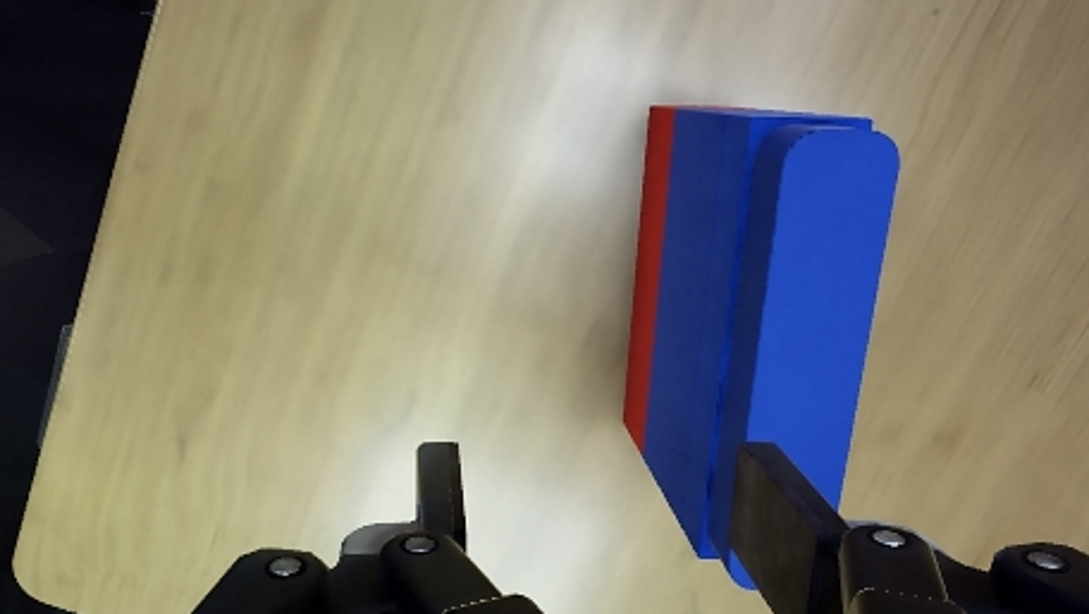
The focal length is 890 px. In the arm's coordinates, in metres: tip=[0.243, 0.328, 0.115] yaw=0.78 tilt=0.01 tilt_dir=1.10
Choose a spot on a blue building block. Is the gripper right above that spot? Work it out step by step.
Blue building block: at (772, 397)
Spot straight below the gripper: (511, 282)
Offset right in the picture ≈ 0.056 m
Offset up in the picture ≈ -0.002 m
Picture right, in the arm's axes = (cos(yaw), sin(yaw)) = (cos(0.78), sin(0.78)) = (0.711, 0.703)
Picture up, in the arm's axes = (-sin(yaw), cos(yaw)) = (-0.703, 0.711)
Move = offset right * picture right + offset up * picture up = 0.056 * (0.711, 0.703) + (-0.002) * (-0.703, 0.711) = (0.041, 0.038) m
New position = tip + move = (0.243, 0.328) + (0.041, 0.038) = (0.284, 0.366) m
Length of the move = sqrt(0.041^2 + 0.038^2) = 0.056 m
Lined up (within 0.02 m)? 0.056 >= 0.02, so no
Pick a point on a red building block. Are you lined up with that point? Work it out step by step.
Red building block: at (653, 163)
Spot straight below the gripper: (511, 282)
Offset right in the picture ≈ 0.049 m
Offset up in the picture ≈ 0.046 m
Picture right, in the arm's axes = (cos(yaw), sin(yaw)) = (cos(0.78), sin(0.78)) = (0.711, 0.703)
Picture up, in the arm's axes = (-sin(yaw), cos(yaw)) = (-0.703, 0.711)
Move = offset right * picture right + offset up * picture up = 0.049 * (0.711, 0.703) + 0.046 * (-0.703, 0.711) = (0.003, 0.067) m
New position = tip + move = (0.243, 0.328) + (0.003, 0.067) = (0.246, 0.395) m
Length of the move = sqrt(0.003^2 + 0.067^2) = 0.067 m
Lined up (within 0.02 m)? 0.067 >= 0.02, so no
